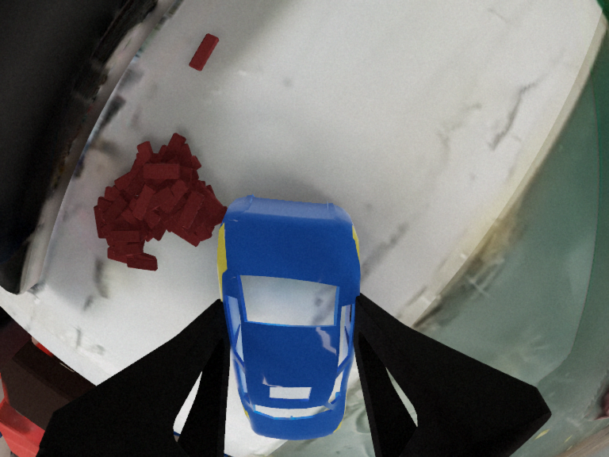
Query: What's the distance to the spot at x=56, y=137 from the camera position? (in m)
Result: Approx. 0.087 m
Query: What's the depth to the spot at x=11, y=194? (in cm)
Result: Approx. 8.3 cm
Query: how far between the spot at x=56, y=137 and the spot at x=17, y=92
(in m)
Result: Approx. 0.028 m
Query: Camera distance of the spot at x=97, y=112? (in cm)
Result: Approx. 9.5 cm
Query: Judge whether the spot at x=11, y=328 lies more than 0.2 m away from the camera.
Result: Yes
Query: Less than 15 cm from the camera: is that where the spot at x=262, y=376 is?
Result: Yes
